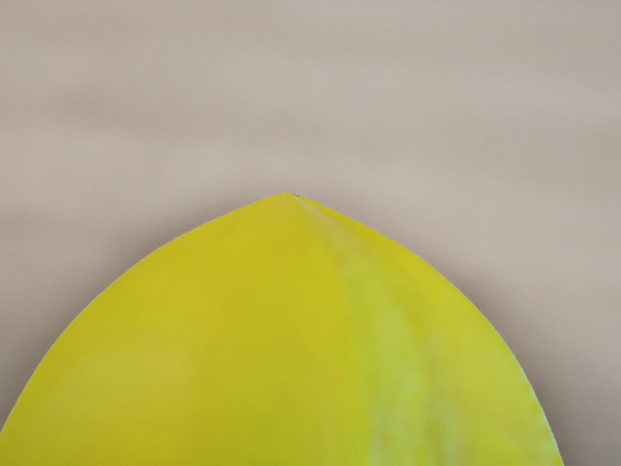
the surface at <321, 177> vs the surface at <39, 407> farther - the surface at <321, 177>
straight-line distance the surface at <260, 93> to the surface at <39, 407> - 2.0 in
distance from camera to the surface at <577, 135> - 4.0 in
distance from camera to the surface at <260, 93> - 4.0 in
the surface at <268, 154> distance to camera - 4.0 in
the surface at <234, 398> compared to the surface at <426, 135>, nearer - the surface at <234, 398>
